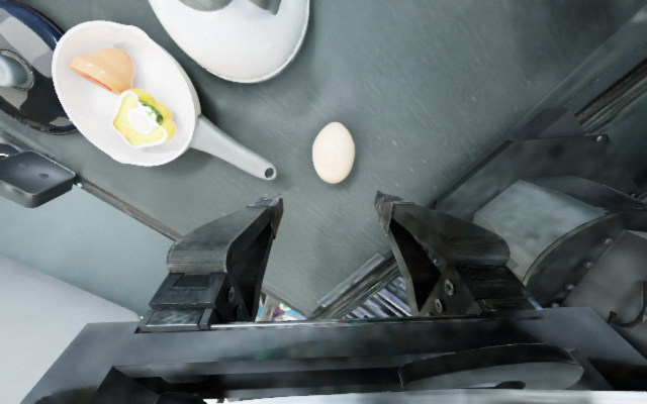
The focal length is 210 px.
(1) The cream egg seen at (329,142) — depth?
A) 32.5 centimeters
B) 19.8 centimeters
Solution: B) 19.8 centimeters
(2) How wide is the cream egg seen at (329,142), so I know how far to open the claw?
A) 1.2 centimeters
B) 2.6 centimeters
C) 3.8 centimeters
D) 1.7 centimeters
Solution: C) 3.8 centimeters
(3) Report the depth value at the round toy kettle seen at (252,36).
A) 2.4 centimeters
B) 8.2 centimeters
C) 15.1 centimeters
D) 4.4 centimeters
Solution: C) 15.1 centimeters
